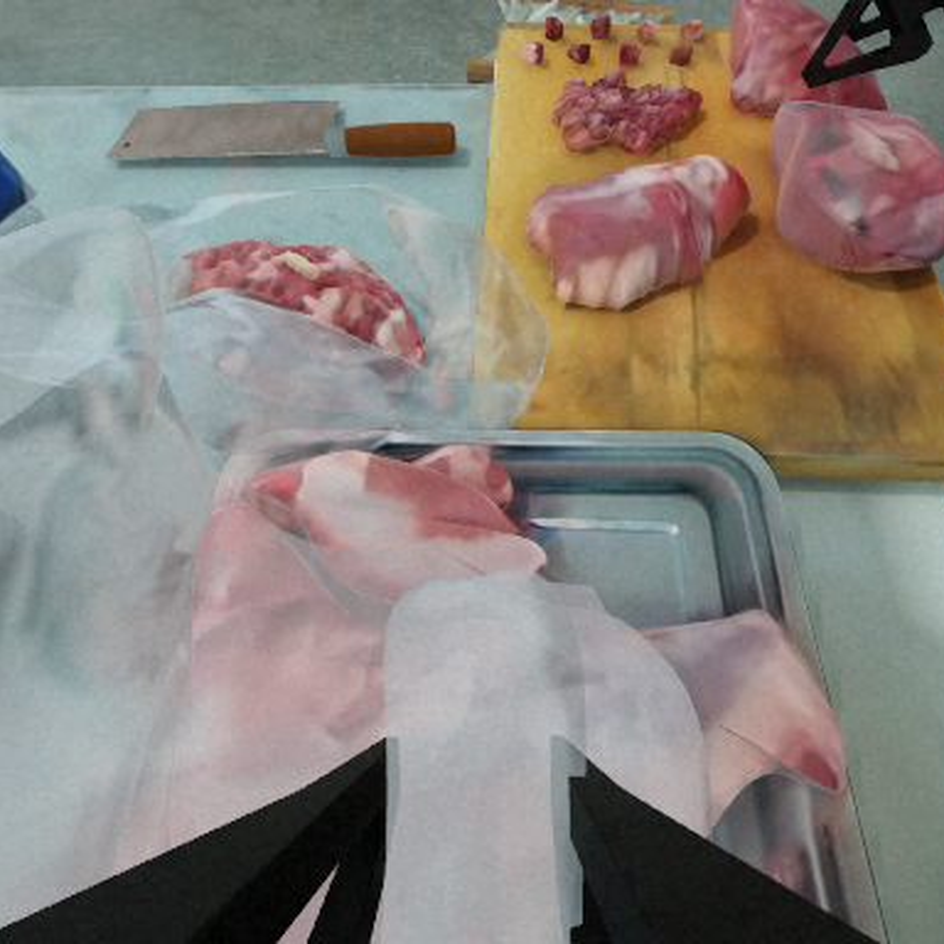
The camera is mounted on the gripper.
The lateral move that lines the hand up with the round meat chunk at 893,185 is 10.0in to the right.
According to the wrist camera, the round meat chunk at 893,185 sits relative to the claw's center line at 8.9in up.
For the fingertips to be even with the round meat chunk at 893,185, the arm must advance 9.0in.
